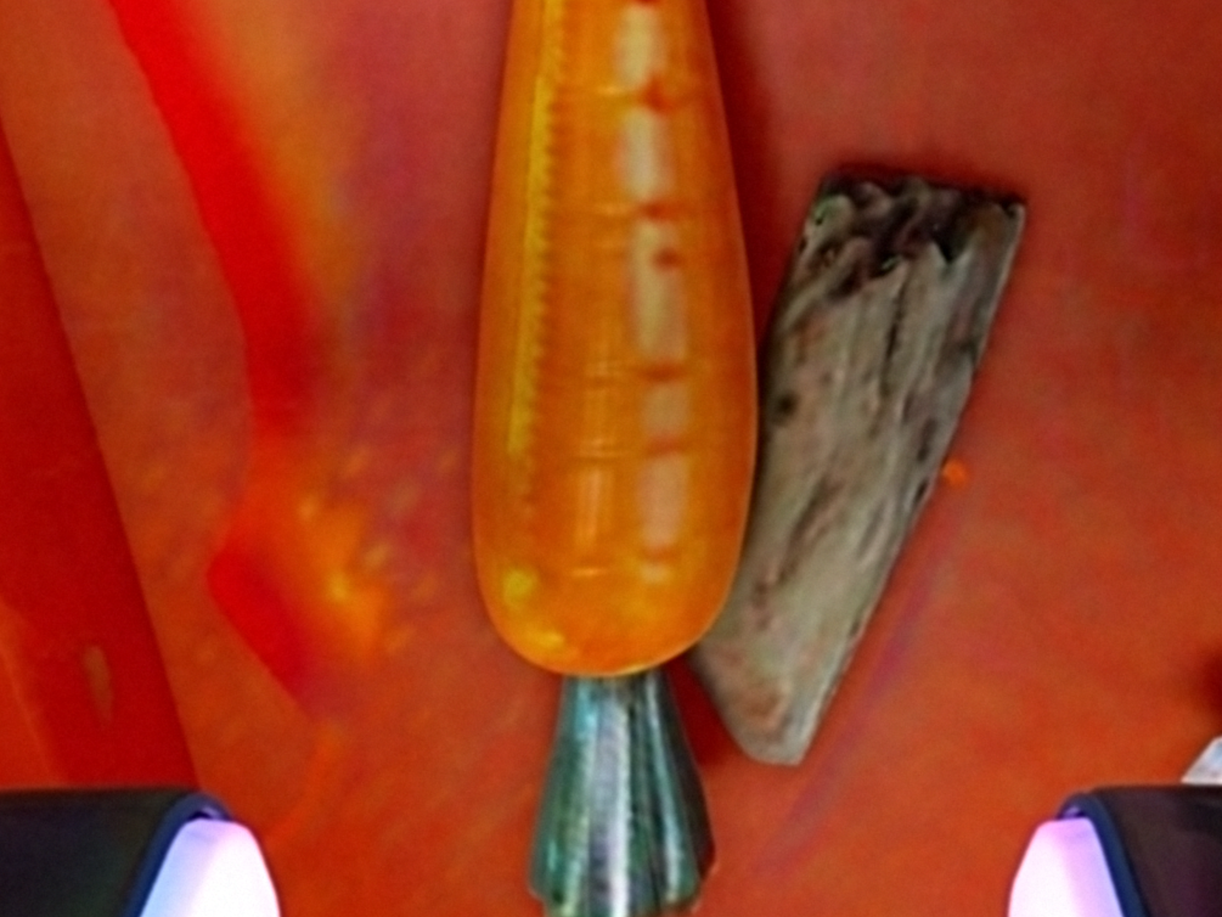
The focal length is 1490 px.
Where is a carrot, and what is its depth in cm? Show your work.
Location: (609, 39)
Opposite edges: (481, 304), (752, 319)
Span in the image = √((752 - 481)² + (319 - 304)²) = 271 px
True span ≈ 2.5 cm
Depth = focal length · true span / span in the image = 1490 · 2.5 / 271 = 13.7 cm
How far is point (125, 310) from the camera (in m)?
0.160
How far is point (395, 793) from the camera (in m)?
0.185
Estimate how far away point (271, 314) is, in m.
0.159
